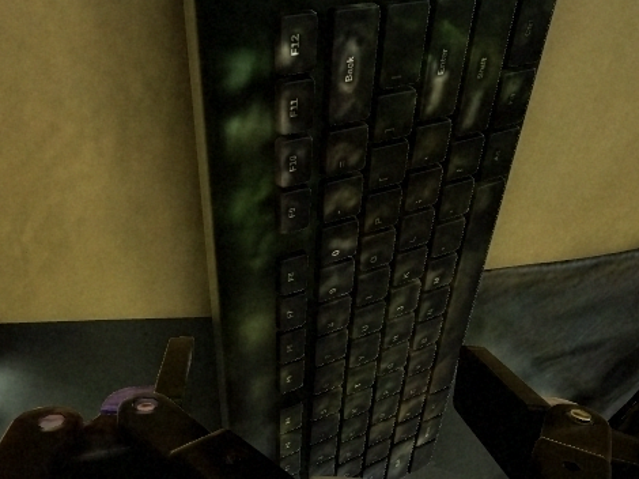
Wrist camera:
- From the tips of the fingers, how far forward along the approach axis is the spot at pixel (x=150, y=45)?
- Around 1.8cm
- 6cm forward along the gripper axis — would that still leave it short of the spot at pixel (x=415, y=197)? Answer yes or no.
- No
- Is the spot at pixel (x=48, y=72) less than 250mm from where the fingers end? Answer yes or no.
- Yes
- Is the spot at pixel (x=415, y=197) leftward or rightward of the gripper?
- Right
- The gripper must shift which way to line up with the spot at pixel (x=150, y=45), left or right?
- Left
